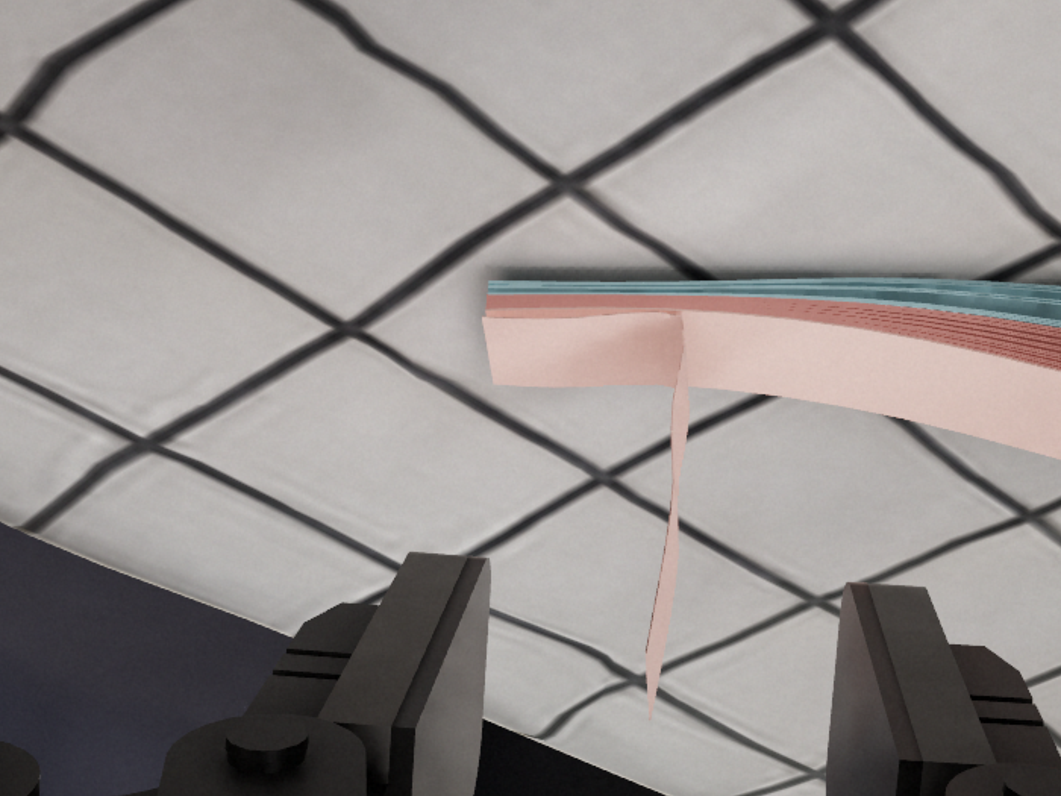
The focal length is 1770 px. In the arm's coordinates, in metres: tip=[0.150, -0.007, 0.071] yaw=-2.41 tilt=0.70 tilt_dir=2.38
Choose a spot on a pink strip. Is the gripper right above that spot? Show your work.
Pink strip: at (594, 354)
Where the gripper would land: (657, 125)
Gap right in the image ≈ -0.007 m
Gap up in the image ≈ -0.033 m
Image right, in the arm's axes = (cos(yaw), sin(yaw)) = (cos(-2.41), sin(-2.41)) = (-0.744, -0.668)
Image up, in the arm's axes = (-sin(yaw), cos(yaw)) = (0.668, -0.744)
Move = gap right * image right + gap up * image up = -0.007 * (-0.744, -0.668) + (-0.033) * (0.668, -0.744) = (-0.017, 0.029) m
New position = tip + move = (0.150, -0.007) + (-0.017, 0.029) = (0.133, 0.022) m
Length of the move = sqrt((-0.017)^2 + 0.029^2) = 0.034 m
Lined up (within 0.02 m)? 0.034 >= 0.02, so no
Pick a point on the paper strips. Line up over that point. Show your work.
Paper strips: at (926, 346)
Where the gripper would land: (657, 125)
Gap right in the image ≈ 0.033 m
Gap up in the image ≈ -0.025 m
Image right, in the arm's axes = (cos(yaw), sin(yaw)) = (cos(-2.41), sin(-2.41)) = (-0.744, -0.668)
Image up, in the arm's axes = (-sin(yaw), cos(yaw)) = (0.668, -0.744)
Move = gap right * image right + gap up * image up = 0.033 * (-0.744, -0.668) + (-0.025) * (0.668, -0.744) = (-0.041, -0.003) m
New position = tip + move = (0.150, -0.007) + (-0.041, -0.003) = (0.109, -0.010) m
Length of the move = sqrt((-0.041)^2 + (-0.003)^2) = 0.041 m
Lined up already (within 0.02 m)? 0.041 >= 0.02, so no
